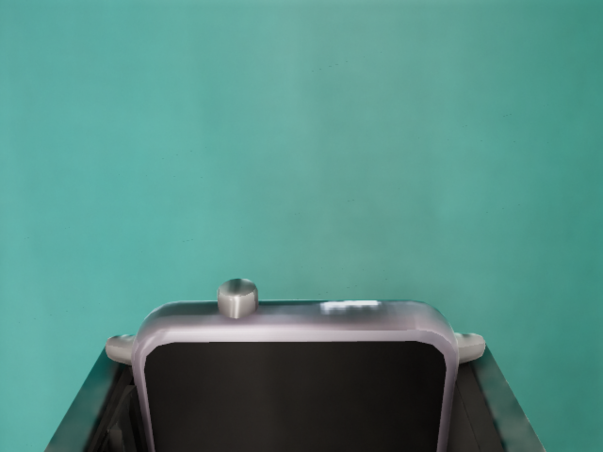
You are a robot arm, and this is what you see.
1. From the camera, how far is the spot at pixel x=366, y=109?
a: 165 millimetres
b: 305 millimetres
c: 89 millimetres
a
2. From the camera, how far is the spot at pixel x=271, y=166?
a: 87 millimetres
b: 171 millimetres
b
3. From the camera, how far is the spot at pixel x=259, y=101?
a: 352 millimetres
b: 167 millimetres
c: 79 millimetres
b
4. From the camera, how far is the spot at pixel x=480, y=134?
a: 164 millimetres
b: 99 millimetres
a
